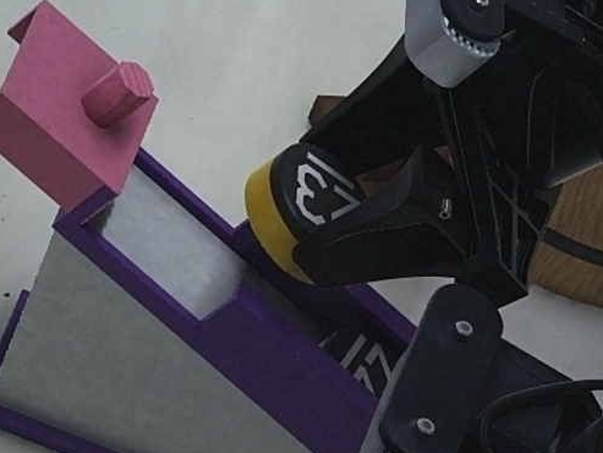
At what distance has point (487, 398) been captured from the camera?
154.3cm

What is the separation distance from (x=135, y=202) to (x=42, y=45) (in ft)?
0.249

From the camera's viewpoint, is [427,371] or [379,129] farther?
[379,129]

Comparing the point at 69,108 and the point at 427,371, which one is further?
the point at 69,108

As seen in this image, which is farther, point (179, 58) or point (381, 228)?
point (179, 58)

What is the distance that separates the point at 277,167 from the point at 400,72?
0.057 m

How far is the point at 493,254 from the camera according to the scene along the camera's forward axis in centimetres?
176.6

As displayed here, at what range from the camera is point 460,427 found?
1.528m

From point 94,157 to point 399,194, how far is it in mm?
120

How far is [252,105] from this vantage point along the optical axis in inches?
83.02

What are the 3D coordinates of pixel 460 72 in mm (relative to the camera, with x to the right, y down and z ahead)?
(55, -53, 1745)

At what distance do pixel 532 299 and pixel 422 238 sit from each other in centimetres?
25.6

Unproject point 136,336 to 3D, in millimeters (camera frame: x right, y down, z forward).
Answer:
(-62, 41, 1881)

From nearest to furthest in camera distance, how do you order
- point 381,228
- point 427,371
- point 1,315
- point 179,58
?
point 427,371
point 381,228
point 1,315
point 179,58

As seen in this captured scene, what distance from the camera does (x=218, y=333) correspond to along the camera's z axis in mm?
1871

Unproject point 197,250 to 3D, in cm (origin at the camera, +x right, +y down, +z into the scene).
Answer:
(-3.9, 0.9, 190.6)

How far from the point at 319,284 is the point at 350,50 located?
1.072 feet

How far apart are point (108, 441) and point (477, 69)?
0.730 ft

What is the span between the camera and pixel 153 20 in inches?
83.85

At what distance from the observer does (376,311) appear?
75.47 inches

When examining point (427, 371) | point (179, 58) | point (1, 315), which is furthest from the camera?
point (179, 58)

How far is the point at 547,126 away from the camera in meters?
1.783

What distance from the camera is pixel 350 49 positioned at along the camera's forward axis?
2.158 m
